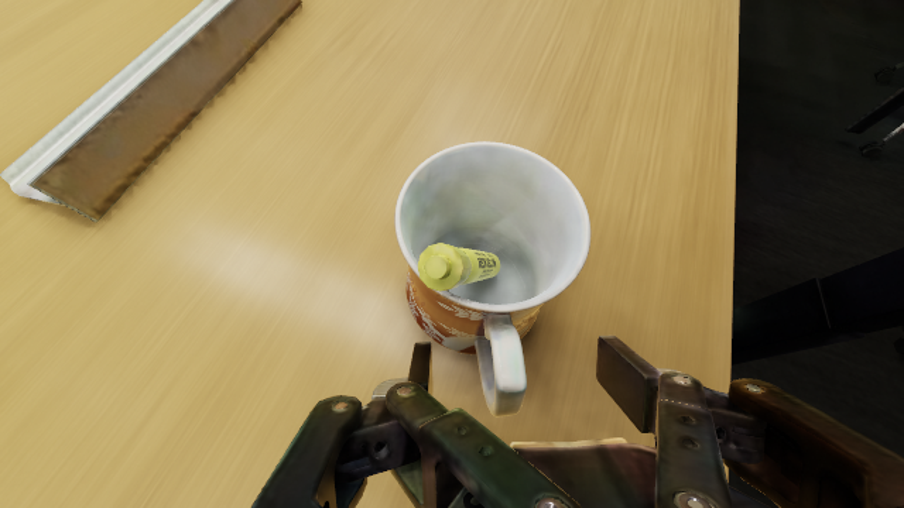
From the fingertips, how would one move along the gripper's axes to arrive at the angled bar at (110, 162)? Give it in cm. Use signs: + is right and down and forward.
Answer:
-27.0, -9.4, 11.8
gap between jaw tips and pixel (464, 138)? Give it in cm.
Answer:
20.7
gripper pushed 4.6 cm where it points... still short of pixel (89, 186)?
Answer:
Yep.
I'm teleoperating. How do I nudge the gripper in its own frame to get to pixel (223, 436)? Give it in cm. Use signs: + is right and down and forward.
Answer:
-15.5, 6.2, 2.9
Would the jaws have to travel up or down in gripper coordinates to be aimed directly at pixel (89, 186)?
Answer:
up
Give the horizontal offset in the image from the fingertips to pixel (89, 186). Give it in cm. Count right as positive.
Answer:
-27.7
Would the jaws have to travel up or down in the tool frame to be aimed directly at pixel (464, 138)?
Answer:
up
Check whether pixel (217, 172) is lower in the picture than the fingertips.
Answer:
Nope.
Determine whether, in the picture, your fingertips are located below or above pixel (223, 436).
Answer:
Above.
